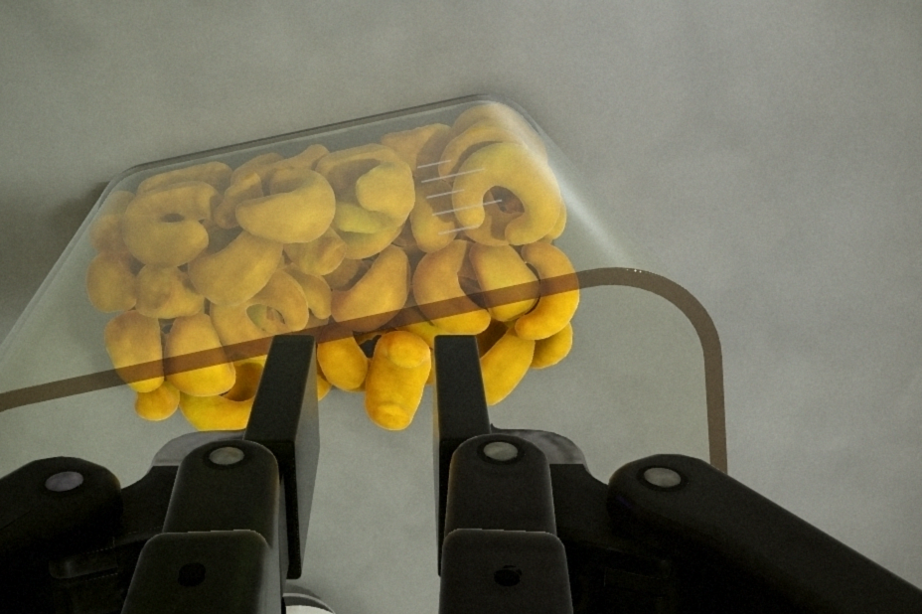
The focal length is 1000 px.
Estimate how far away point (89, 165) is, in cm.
32.1
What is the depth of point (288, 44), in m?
0.310
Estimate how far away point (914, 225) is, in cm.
35.9
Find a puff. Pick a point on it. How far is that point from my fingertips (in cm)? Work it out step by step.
Where the fingertips would meet: at (380, 389), depth ≈ 16.7 cm
Puff: at (395, 372), depth ≈ 32.5 cm
Forward = object depth − fingertip depth = 32.5 − 16.7 = 15.8 cm
Right of the fingertips ≈ 0.0 cm
Down from the fingertips ≈ 0.6 cm
Total distance = √(forward² + right² + down²) = √(15.8² + 0.0² + 0.6²) = 15.8 cm
